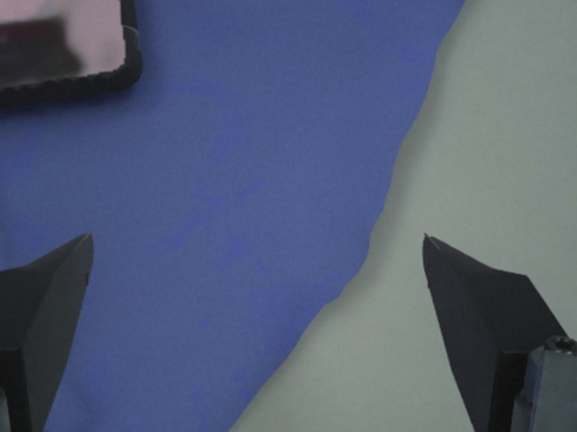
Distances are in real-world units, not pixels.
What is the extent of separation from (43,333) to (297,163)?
0.441 feet

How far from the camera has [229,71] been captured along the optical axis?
260 mm

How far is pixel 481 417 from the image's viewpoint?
5.30 inches

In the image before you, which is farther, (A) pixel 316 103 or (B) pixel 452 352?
(A) pixel 316 103

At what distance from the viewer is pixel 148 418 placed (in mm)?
240

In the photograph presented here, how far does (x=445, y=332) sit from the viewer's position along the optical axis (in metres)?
0.16

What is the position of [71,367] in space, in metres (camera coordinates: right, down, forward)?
(-0.067, 0.047, 0.243)

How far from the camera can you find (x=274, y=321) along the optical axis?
248 millimetres

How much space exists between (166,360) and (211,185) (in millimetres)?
57

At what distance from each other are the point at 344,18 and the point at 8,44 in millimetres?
110

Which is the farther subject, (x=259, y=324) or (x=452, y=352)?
(x=259, y=324)

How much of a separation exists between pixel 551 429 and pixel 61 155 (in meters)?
0.20

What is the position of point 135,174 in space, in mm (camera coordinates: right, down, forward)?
(-50, -14, 253)

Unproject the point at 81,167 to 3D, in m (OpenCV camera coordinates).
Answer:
(-0.068, -0.016, 0.253)

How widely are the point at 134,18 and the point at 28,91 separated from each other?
42mm

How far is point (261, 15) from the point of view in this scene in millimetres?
261

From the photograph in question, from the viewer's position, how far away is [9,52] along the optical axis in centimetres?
24.4

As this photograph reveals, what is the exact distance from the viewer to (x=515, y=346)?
12.7 centimetres

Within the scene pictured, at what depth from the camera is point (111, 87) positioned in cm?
24.8

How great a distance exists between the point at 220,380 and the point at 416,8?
0.14 metres
